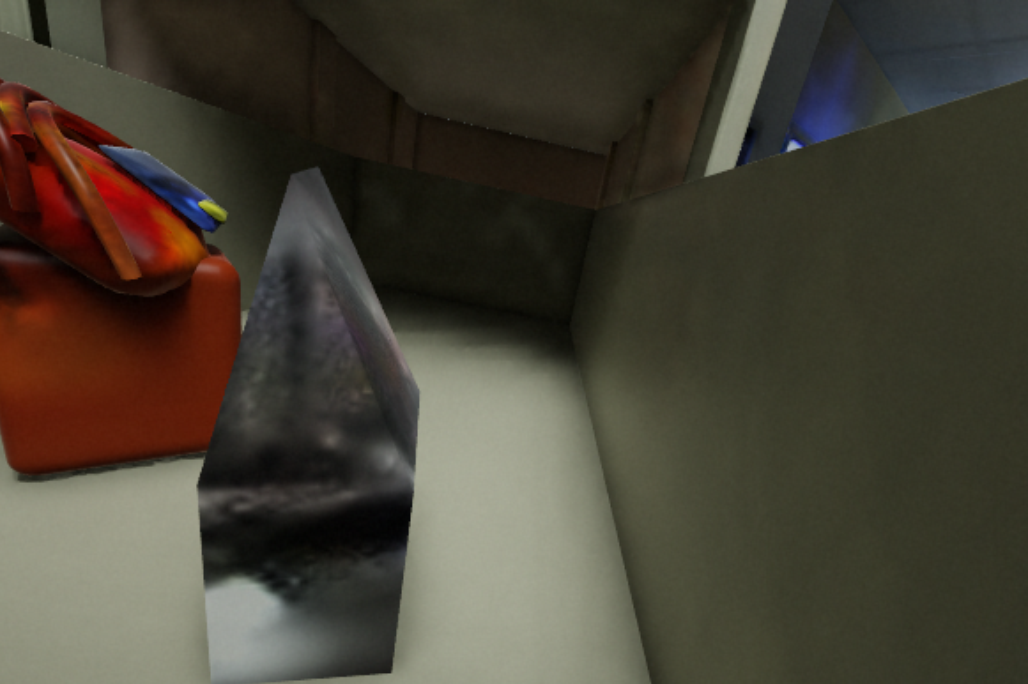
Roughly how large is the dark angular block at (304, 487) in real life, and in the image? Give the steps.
Real size: about 15.0 cm
Edge pixels: (293, 680), (324, 180)
Size in pixels = sqrt((324 - 293)^2 + (680 - 180)^2) = 501 px
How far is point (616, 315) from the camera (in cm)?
30.6
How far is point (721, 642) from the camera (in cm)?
10.5
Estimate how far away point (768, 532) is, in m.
0.095
